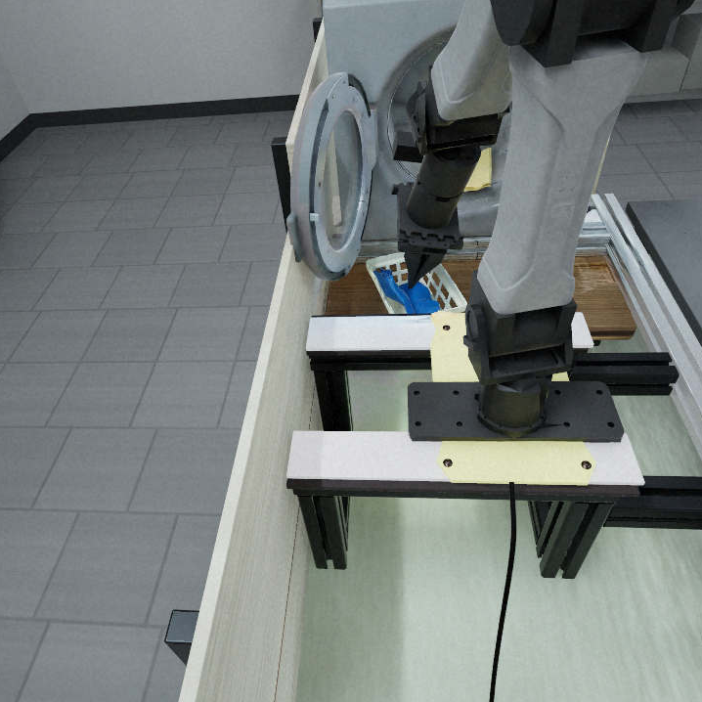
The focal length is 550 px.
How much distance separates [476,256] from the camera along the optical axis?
90.6cm

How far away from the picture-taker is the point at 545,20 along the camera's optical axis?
11.35 inches

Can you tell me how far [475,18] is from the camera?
41.1cm

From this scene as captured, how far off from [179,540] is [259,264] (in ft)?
4.184

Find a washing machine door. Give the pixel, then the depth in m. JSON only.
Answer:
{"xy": [324, 213], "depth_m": 0.643}

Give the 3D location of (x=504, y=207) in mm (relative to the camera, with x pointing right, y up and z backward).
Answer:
(115, 108, -418)

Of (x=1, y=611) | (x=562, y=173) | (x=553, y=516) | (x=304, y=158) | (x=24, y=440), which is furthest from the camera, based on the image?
(x=24, y=440)

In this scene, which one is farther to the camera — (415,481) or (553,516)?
(553,516)

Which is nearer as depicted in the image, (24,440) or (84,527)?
(84,527)

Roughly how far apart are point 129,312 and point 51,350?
330mm

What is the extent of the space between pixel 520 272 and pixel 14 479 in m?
1.810

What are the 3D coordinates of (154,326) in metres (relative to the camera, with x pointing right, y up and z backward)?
(-0.787, 0.101, -2.174)

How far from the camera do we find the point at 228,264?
7.985 feet

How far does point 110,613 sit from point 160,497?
0.334 metres

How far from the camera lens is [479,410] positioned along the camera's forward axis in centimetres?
56.3

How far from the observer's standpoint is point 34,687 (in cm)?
128.6

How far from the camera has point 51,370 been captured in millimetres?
2036

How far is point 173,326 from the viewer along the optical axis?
7.107ft
